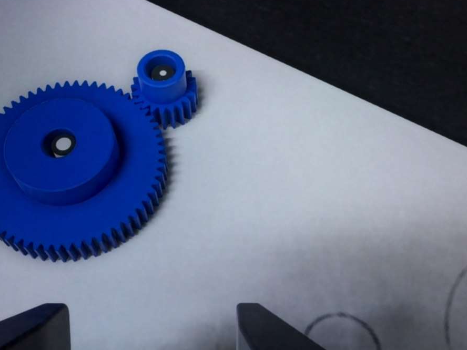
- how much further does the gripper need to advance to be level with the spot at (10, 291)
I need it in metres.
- About 0.066 metres.
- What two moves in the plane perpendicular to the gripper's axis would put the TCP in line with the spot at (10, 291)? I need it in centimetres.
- Left by 5.2 centimetres, then down by 2.0 centimetres.
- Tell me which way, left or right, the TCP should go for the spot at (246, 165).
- Right.
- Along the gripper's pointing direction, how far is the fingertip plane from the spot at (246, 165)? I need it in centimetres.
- About 9.4 centimetres.
